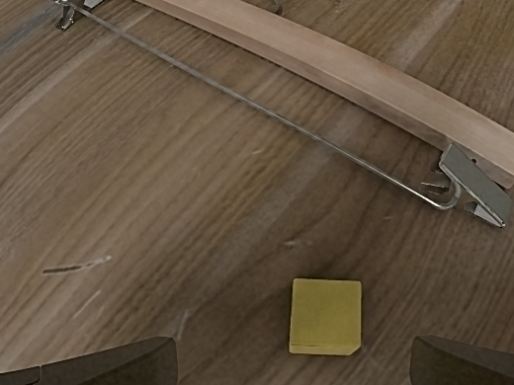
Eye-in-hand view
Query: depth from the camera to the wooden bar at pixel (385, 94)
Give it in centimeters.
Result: 21.0 cm
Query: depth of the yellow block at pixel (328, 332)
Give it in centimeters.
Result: 13.8 cm
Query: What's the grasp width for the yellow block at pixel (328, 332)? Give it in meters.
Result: 0.025 m
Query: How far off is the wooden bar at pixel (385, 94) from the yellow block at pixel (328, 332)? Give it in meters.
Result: 0.127 m
